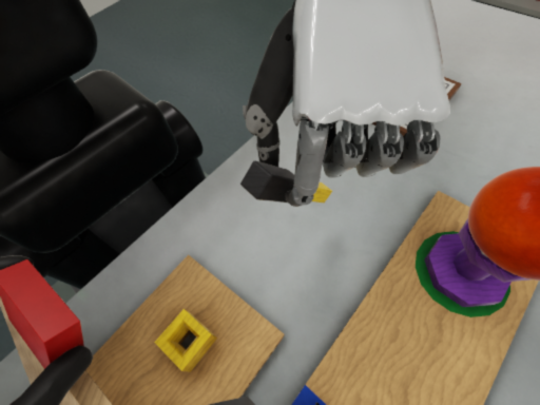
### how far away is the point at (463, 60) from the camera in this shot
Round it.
The depth is 45 cm.

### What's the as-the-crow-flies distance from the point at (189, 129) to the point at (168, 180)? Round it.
Somewhere around 10 cm.

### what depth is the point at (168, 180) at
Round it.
Maybe 56 cm.

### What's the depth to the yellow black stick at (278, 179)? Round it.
20 cm.

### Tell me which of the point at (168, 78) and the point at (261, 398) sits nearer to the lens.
The point at (261, 398) is closest.

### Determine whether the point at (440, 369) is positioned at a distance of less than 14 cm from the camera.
No.

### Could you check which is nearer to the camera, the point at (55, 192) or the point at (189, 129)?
The nearer one is the point at (55, 192).

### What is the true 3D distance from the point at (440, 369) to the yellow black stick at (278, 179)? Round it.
That's roughly 20 cm.

